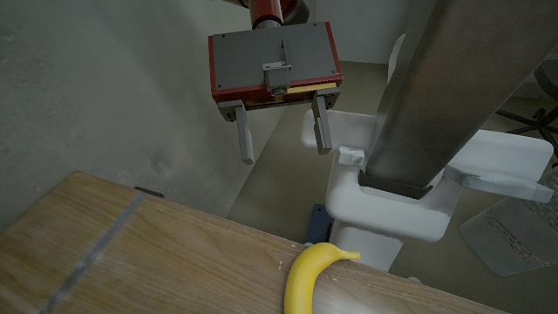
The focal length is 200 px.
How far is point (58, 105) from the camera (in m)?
0.434
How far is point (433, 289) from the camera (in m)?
0.286
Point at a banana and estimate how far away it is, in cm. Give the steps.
Position in the image: (297, 284)
Endpoints: (284, 308), (338, 247)
Apparent span = √((338 - 284)² + (308 - 247)²) = 81 px
Actual span ≈ 11.1 cm
Distance = focal length × actual span / apparent span = 200 × 11.1 / 81 = 27.4 cm
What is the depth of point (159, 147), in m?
0.698
